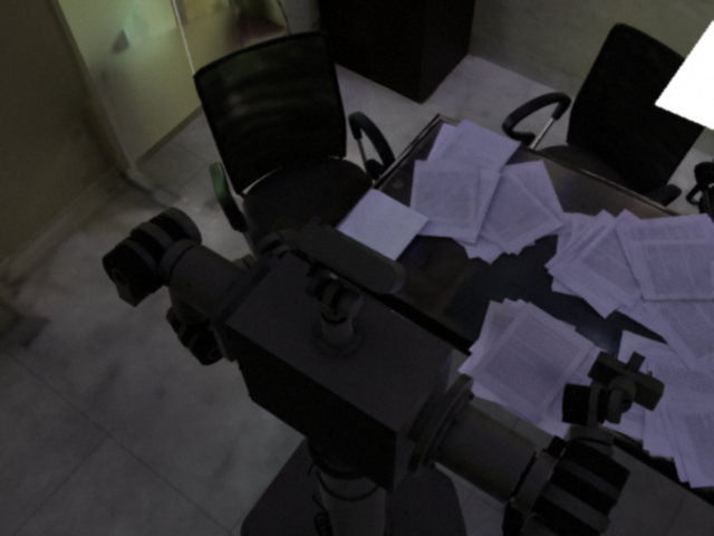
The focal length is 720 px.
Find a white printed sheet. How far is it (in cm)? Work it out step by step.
Location: (531, 341)
Edges: (499, 336), (564, 384)
Size in the image = √((564 − 499)² + (384 − 336)²) = 81 px
True size ≈ 21.1 cm
Distance = focal length × true size / size in the image = 720 × 21.1 / 81 = 187.6 cm
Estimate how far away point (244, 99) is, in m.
2.47
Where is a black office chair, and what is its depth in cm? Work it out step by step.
Location: (252, 89)
Edges: (210, 175), (343, 109)
Size in the image = √((343 − 210)² + (175 − 109)²) = 148 px
True size ≈ 52.8 cm
Distance = focal length × true size / size in the image = 720 × 52.8 / 148 = 256.9 cm
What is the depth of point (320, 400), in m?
1.10
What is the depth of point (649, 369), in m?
1.93
